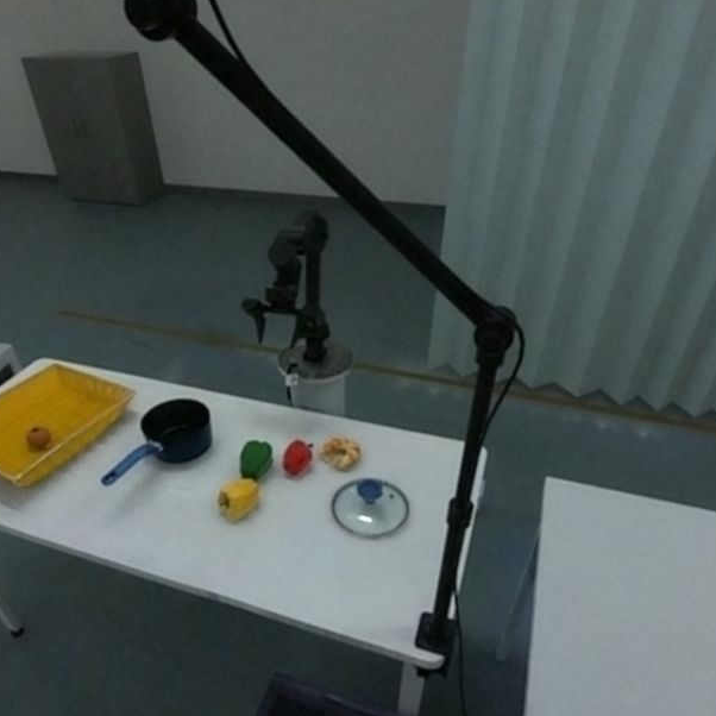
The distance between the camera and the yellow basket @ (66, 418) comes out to 4.7 feet.
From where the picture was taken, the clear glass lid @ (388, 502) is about 3.9 feet away.
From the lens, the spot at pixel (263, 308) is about 4.3 feet away.
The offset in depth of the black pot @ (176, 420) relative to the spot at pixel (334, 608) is 1.4 feet.
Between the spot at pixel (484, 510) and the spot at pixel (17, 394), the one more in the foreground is the spot at pixel (17, 394).
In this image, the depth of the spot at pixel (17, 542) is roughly 6.5 feet.
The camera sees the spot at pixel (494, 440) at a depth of 8.4 feet.
